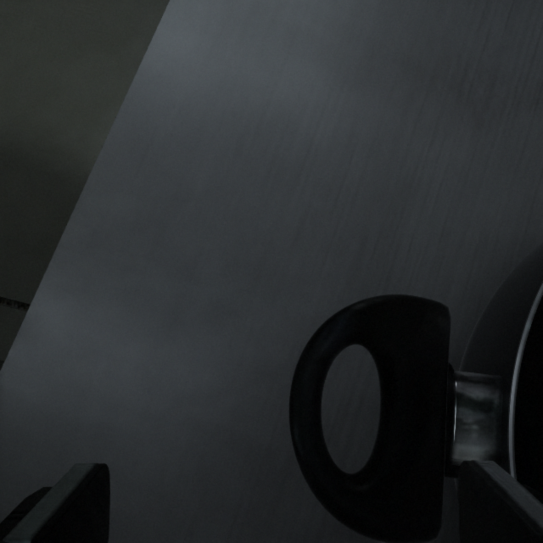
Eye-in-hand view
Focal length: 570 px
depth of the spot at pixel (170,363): 298 mm
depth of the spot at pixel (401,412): 187 mm
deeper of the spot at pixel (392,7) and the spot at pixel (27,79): the spot at pixel (27,79)
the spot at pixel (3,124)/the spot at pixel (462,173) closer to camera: the spot at pixel (462,173)
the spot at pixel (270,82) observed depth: 335 mm
